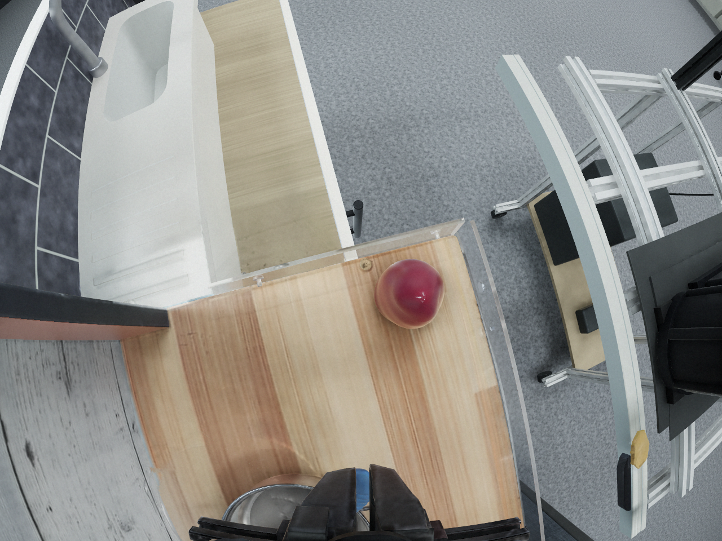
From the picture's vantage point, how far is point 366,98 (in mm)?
907

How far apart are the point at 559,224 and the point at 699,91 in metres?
0.431

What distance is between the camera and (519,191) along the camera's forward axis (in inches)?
34.27

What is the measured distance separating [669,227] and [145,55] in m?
1.482

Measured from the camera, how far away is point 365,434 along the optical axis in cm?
19.8

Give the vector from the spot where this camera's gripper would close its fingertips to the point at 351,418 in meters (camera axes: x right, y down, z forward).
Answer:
(-0.006, 0.004, 0.081)

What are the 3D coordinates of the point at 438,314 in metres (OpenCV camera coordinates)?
(0.049, 0.028, 0.212)

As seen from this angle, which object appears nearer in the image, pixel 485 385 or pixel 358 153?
pixel 485 385

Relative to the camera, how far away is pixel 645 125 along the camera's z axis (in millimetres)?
945

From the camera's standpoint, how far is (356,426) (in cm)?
19.9

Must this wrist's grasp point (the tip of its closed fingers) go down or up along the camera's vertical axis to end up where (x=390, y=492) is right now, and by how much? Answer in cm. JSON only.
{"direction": "up", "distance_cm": 1.7}

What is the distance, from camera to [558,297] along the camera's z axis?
73.8cm

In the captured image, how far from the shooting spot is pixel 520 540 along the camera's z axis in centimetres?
7.1

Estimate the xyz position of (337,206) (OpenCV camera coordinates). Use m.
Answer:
(-0.024, -0.064, 0.343)

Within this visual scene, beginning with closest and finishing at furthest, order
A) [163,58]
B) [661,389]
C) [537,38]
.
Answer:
[661,389]
[163,58]
[537,38]

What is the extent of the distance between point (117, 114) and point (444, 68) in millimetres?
971

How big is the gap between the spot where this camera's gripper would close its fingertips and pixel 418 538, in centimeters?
5.4

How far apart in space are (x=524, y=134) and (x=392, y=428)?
38.82 inches

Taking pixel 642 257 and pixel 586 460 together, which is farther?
pixel 586 460

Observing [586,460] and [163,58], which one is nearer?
[163,58]

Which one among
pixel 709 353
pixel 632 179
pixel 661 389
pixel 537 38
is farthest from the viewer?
pixel 537 38

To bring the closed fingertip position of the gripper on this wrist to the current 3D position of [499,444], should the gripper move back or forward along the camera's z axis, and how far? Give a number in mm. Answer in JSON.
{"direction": "forward", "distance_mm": 79}

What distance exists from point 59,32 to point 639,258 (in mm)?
537

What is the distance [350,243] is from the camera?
33.7 centimetres

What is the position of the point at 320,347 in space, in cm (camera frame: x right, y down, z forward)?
(-2.5, 4.7, 20.7)

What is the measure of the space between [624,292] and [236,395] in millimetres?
325

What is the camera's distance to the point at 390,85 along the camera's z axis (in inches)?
36.13
